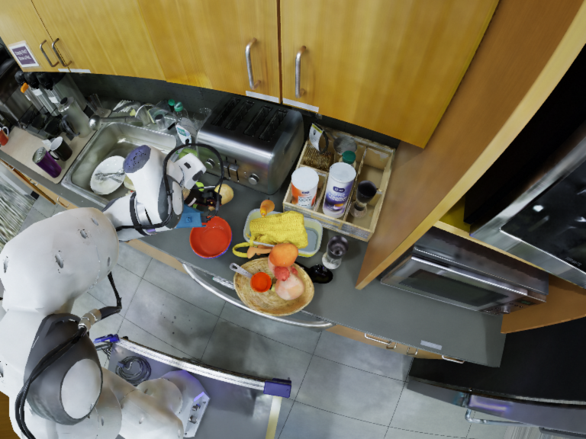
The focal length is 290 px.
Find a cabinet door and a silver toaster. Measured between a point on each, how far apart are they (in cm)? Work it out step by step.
Cabinet door: at (120, 30), depth ≈ 47.7 cm
Silver toaster: at (248, 150), depth ≈ 84.2 cm
Gap across the image ≈ 34.5 cm
Depth gap = 84.2 - 47.7 = 36.5 cm
Distance = √(gap across the image² + depth gap²) = √(34.5² + 36.5²) = 50.2 cm
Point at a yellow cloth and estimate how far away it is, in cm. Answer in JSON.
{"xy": [286, 232], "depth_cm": 86.6}
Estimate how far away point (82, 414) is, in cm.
18.5
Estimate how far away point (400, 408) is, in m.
1.390
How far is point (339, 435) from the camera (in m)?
1.331
